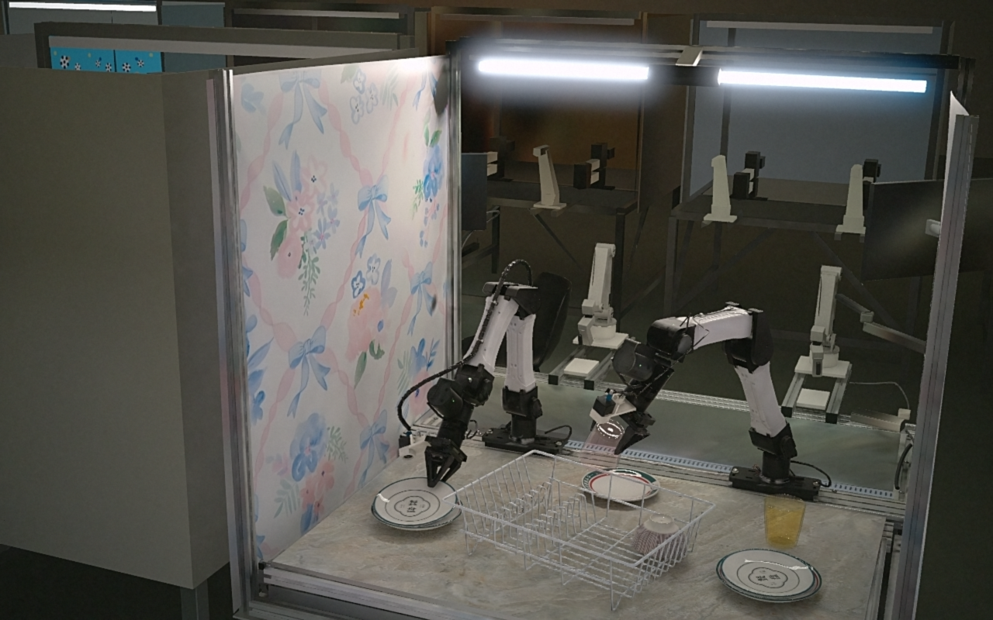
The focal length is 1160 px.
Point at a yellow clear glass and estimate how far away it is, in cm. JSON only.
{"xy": [792, 511], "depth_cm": 240.0}
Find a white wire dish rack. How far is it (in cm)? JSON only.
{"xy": [510, 524], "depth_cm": 219.5}
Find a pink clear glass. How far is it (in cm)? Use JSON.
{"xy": [591, 452], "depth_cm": 234.0}
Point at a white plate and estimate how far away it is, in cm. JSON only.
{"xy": [392, 499], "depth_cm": 248.7}
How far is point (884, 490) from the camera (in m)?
2.645
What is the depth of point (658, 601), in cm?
215.5
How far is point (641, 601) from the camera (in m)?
2.157
